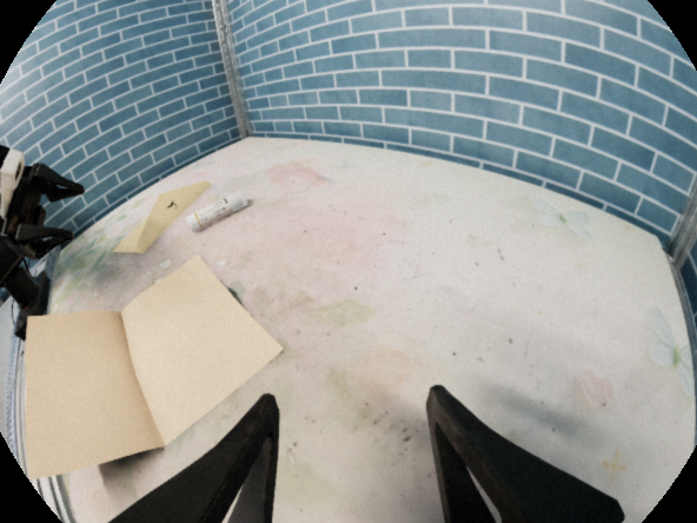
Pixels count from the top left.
Input: What's the range from the camera to the brown folded paper at x=95, y=404?
A) 20.0 cm
B) 8.5 cm
C) 30.7 cm
D) 13.0 cm
Output: D
Input: Could you check which is nearer to the camera, the white glue stick at x=210, y=217 or point x=365, y=370?
A) point x=365, y=370
B) the white glue stick at x=210, y=217
Output: A
Input: closest to cam between point x=217, y=391 and the tan envelope at x=154, y=222?
A) the tan envelope at x=154, y=222
B) point x=217, y=391
Output: B
Input: Calculate the distance from the white glue stick at x=210, y=217 to the brown folded paper at x=95, y=404.
A) 29.1 cm
B) 109.8 cm
C) 56.5 cm
Output: A
Input: Estimate the distance from the camera to point x=108, y=278.
A) 30.2 cm
B) 11.9 cm
C) 19.0 cm
Output: A
Input: Say whether point x=436, y=117 is located less than 30 cm from the camera that shot this.
A) No
B) Yes
Output: A
Input: By how much does the camera's distance to point x=60, y=262 exceed its distance to point x=266, y=464?
A) 8.6 cm
B) 20.2 cm
C) 13.2 cm
D) 31.0 cm
Output: D
Input: From where this photo was taken, how far away is point x=310, y=163?
A) 29.2 cm
B) 86.9 cm
C) 50.4 cm
D) 16.9 cm
Output: C
